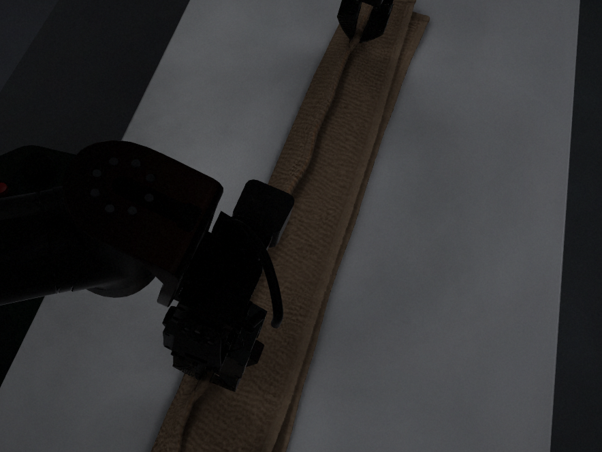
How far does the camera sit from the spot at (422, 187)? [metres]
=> 0.960 metres
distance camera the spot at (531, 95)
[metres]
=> 1.045 metres
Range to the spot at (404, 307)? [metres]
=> 0.868 metres
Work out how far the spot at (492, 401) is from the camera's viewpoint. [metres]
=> 0.809 metres
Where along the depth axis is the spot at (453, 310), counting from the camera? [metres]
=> 0.867 metres
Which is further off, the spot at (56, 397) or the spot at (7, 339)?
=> The spot at (7, 339)
